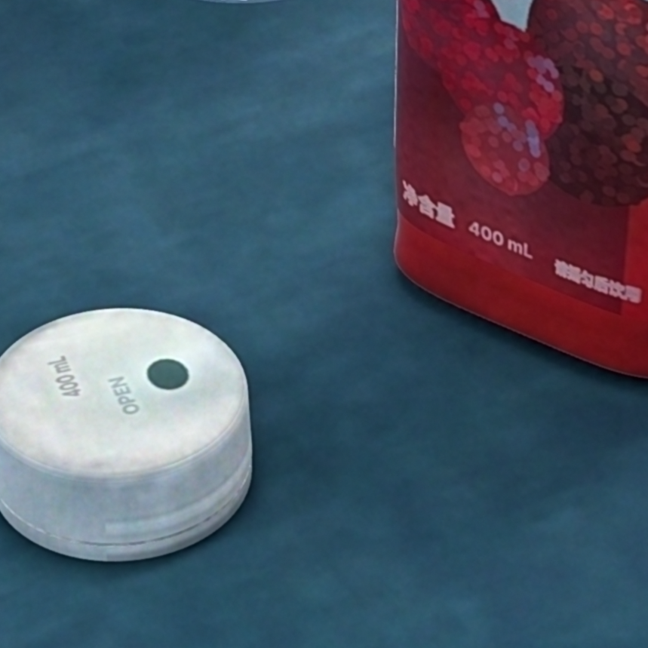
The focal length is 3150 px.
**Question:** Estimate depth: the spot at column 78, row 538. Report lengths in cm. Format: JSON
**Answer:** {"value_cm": 47}

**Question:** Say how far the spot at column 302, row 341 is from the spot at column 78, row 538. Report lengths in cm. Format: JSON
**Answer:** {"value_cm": 6}

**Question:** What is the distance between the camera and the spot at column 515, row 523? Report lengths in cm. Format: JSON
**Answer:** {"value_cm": 48}

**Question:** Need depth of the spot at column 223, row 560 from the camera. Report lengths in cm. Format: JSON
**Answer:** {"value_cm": 47}

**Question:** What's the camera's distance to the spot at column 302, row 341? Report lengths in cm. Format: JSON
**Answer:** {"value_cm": 51}

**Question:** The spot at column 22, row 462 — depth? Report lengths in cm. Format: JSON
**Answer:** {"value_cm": 47}

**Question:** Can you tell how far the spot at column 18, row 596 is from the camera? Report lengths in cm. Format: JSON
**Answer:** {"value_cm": 47}

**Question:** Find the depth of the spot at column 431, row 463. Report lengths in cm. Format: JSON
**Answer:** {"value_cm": 49}

